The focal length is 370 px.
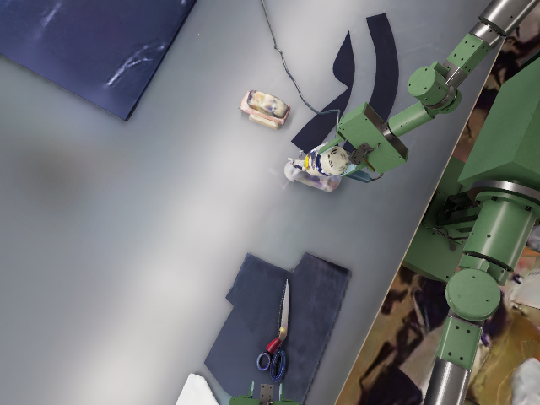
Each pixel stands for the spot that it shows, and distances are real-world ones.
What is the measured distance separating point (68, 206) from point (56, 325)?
35.0 cm

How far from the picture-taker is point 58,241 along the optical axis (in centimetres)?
110.0

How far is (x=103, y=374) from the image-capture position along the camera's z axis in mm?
1049

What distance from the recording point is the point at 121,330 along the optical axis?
41.88 inches

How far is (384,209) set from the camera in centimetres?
110.1

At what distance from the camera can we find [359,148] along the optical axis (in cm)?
80.4

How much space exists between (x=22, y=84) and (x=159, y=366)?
0.977 metres

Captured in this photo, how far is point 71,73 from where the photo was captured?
1147 millimetres

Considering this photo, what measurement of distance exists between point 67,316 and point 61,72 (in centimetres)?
74.8

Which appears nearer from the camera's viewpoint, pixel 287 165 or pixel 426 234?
pixel 287 165

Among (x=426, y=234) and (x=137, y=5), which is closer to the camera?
(x=137, y=5)

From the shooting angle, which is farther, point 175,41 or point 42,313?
point 175,41

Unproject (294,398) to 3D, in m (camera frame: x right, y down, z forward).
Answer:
(0.067, 0.549, 1.022)

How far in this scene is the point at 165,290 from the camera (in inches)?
42.41

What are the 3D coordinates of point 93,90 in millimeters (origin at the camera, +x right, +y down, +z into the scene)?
(-551, -348, 1139)

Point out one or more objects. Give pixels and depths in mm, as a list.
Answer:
- pinkish rectangular block (245, 107): 1100 mm
- electric fabric cutter (331, 164): 871 mm
- curved dark fabric strip (386, 68): 1155 mm
- scissors (284, 300): 1045 mm

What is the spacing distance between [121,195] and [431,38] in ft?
3.596

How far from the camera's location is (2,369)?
3.456 feet
